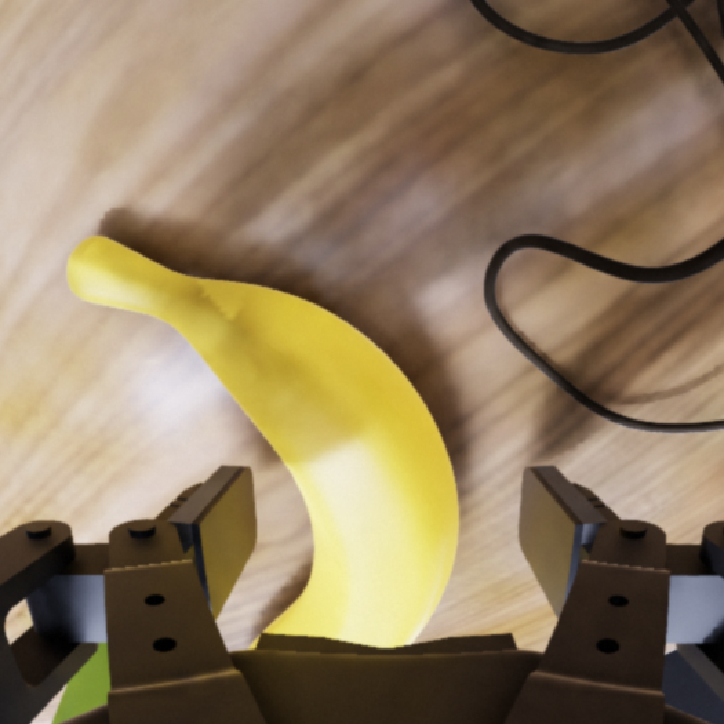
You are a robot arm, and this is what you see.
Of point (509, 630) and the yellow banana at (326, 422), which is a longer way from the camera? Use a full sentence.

Between the yellow banana at (326, 422) and point (509, 630), the one that lies farther from the camera is point (509, 630).

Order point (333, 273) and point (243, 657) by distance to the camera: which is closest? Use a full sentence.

When point (333, 273) and point (243, 657) are compared by distance to the camera, the closer is point (243, 657).

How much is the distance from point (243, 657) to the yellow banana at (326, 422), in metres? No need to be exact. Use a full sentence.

The real-world distance between point (243, 657) and the yellow banana at (326, 422) is approximately 0.05 metres.

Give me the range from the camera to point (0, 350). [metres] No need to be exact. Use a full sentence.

Along the camera's viewing axis, point (0, 350) is 0.13 metres out.

